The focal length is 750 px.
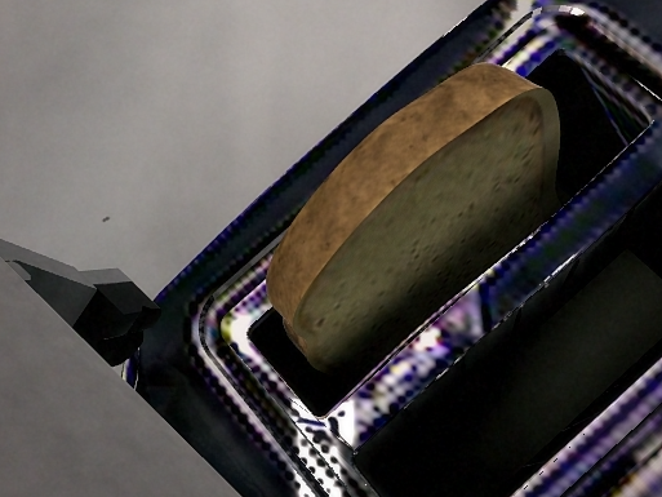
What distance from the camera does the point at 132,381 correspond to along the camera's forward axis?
0.794 ft

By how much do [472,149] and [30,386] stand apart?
0.468ft

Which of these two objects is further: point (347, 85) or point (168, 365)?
point (347, 85)

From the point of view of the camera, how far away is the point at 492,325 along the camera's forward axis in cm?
22.6

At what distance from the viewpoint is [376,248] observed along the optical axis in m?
0.215

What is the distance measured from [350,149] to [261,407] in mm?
89

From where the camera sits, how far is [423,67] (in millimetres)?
255

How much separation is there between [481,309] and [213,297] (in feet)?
0.283

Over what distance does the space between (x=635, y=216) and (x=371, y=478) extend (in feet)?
0.446

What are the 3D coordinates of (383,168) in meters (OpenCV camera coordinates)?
(0.014, -0.021, 0.197)

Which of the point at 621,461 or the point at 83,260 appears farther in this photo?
the point at 83,260

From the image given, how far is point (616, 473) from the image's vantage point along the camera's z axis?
211mm

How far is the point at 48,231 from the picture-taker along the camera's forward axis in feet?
1.562

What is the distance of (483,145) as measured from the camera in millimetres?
214

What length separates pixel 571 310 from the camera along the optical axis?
0.316 meters

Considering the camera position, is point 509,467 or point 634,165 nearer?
point 634,165

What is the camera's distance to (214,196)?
463mm

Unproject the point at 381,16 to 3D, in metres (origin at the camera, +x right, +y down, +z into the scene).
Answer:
(0.032, -0.149, 0.480)

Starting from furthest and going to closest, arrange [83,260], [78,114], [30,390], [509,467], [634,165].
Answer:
[78,114] > [83,260] > [509,467] > [634,165] > [30,390]

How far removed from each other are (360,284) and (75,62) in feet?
1.203

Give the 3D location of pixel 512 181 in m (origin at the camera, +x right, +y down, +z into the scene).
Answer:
(0.060, -0.022, 0.249)

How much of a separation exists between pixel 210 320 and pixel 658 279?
18.9 centimetres

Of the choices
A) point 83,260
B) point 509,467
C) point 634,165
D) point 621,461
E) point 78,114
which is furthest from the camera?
point 78,114
